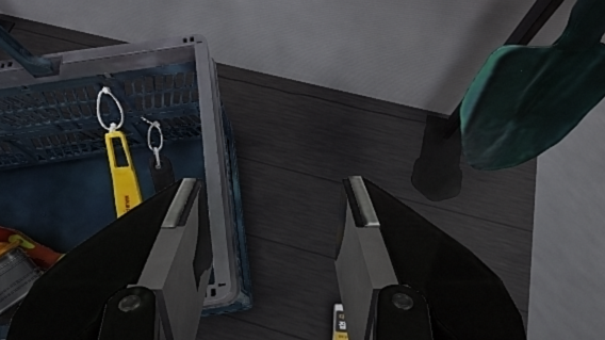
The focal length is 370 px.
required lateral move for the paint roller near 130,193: left
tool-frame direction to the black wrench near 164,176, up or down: down
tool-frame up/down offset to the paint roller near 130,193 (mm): down: 107
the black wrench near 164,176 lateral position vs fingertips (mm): left: 109
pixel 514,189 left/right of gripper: right
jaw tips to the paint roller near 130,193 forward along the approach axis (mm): 192
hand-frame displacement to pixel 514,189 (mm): right: 249; down: 141; forward: 255
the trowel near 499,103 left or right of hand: right
